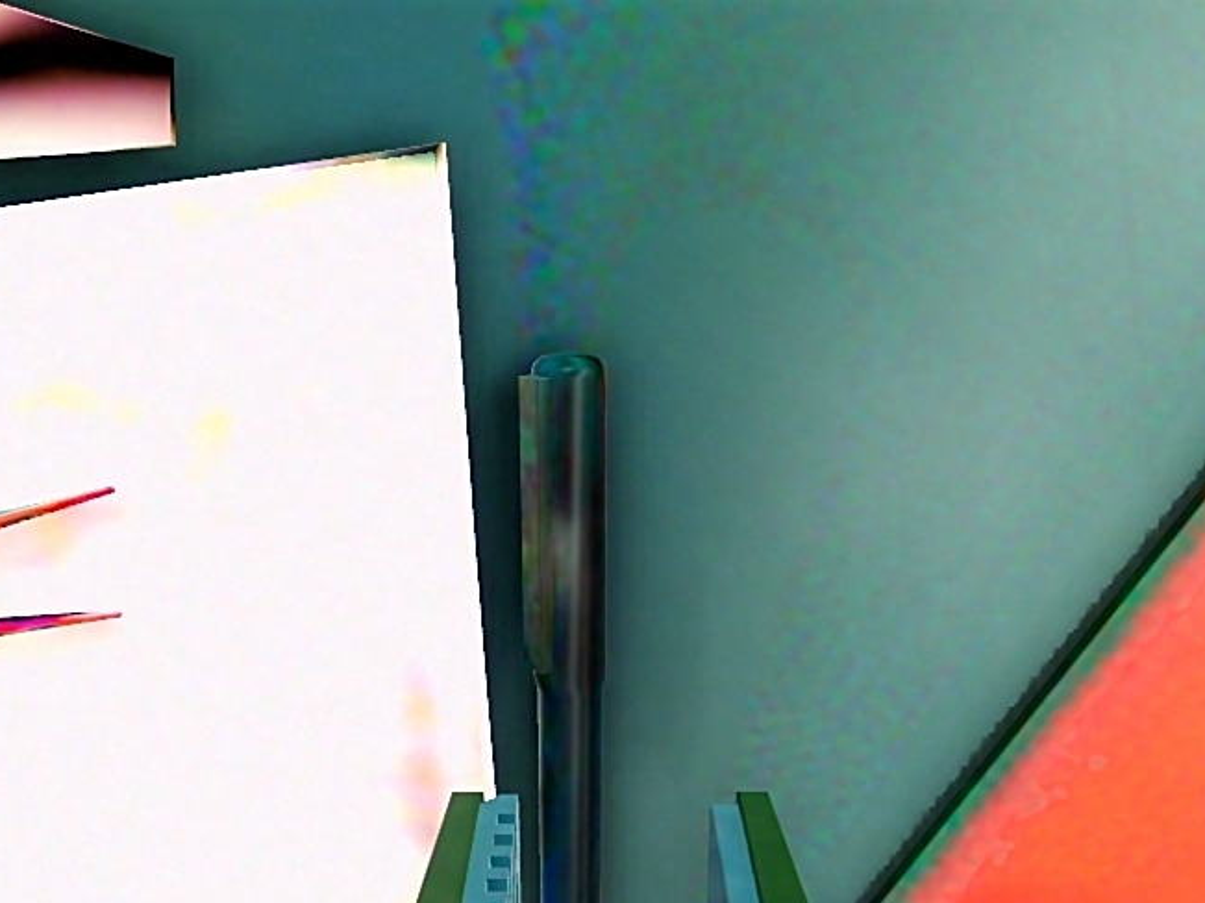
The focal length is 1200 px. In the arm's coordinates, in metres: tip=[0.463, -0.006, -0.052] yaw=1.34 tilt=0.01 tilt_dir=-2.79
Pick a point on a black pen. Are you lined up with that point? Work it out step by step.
Black pen: at (569, 630)
Going straight down, the gripper lands at: (609, 768)
Gap right in the picture: about -0.005 m
Gap up in the picture: about 0.024 m
Picture right, in the arm's axes = (cos(yaw), sin(yaw)) = (cos(1.34), sin(1.34)) = (0.229, 0.973)
Picture up, in the arm's axes = (-sin(yaw), cos(yaw)) = (-0.973, 0.229)
Move = gap right * picture right + gap up * picture up = -0.005 * (0.229, 0.973) + 0.024 * (-0.973, 0.229) = (-0.024, 0.001) m
New position = tip + move = (0.463, -0.006) + (-0.024, 0.001) = (0.439, -0.005) m
Distance to move = sqrt((-0.024)^2 + 0.001^2) = 0.024 m
Lined up (within 0.02 m)? 0.024 >= 0.02, so no
